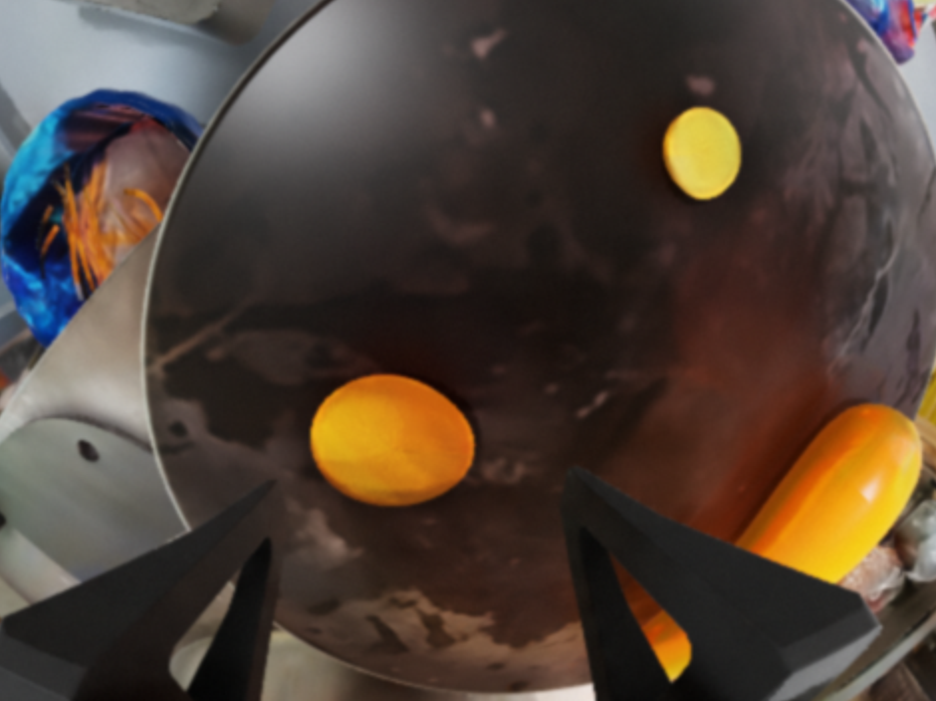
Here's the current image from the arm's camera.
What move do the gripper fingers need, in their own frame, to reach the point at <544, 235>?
3.1 centimetres to the right; 5.7 centimetres up; 3.0 centimetres forward
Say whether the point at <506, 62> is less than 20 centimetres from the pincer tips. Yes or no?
yes
